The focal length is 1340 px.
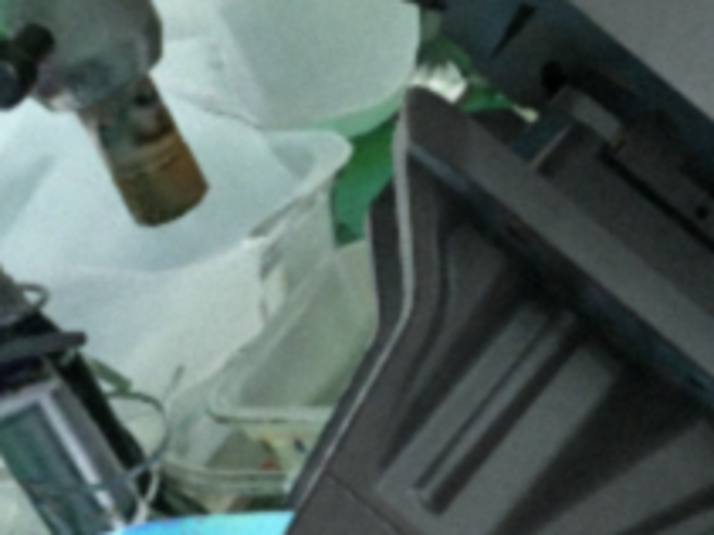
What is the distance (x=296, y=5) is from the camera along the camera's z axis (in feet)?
2.926

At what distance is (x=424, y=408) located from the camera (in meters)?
0.150

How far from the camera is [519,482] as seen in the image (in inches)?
5.96

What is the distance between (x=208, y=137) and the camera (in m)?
0.682

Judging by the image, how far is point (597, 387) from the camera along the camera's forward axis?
15.2 cm

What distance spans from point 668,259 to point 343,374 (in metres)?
0.434

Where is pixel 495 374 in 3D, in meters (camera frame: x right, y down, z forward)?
(0.016, 0.012, 0.152)

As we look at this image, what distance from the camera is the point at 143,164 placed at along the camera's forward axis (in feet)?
0.989

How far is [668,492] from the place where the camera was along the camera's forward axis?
146 millimetres

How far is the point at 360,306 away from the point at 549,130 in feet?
1.296

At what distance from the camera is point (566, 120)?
6.69 inches

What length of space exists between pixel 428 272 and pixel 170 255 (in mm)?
495

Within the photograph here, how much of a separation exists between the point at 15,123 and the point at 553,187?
0.619 meters

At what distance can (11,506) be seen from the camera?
53.5 cm

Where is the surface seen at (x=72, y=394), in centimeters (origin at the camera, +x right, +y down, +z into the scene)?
(-8.8, 3.9, 41.0)

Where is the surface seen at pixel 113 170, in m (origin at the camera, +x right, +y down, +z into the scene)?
(-0.055, -0.022, 0.305)

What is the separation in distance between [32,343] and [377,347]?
0.179 m

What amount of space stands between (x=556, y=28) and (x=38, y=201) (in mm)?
534
